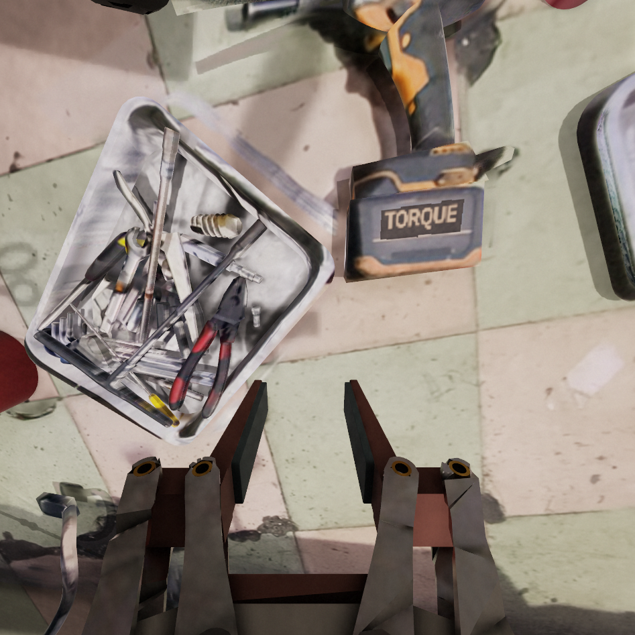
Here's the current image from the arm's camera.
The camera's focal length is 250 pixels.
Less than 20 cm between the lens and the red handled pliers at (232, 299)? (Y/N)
N
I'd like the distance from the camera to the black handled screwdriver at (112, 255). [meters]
About 0.287 m
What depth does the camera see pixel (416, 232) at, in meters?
About 0.231 m
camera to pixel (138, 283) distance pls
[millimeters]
About 312 mm
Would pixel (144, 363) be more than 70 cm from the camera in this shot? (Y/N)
N
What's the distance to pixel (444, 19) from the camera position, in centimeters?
About 21.8 cm
